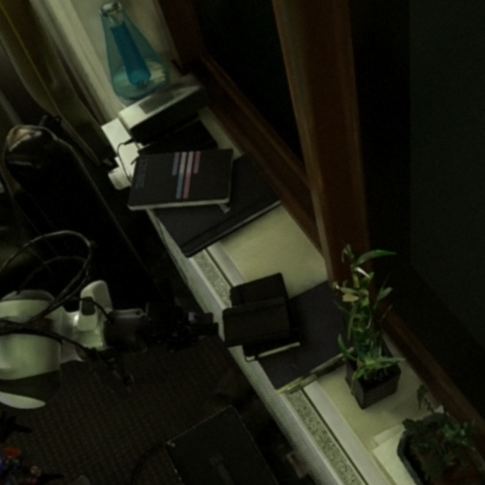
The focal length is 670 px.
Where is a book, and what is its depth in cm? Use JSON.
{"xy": [155, 181], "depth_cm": 129.4}
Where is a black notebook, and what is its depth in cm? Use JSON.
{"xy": [259, 327], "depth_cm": 109.0}
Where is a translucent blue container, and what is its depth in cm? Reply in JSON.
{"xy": [126, 42], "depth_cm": 129.0}
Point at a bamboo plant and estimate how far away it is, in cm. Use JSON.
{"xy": [374, 354], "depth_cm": 96.3}
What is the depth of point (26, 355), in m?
1.003
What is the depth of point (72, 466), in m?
2.233
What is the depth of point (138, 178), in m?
1.303
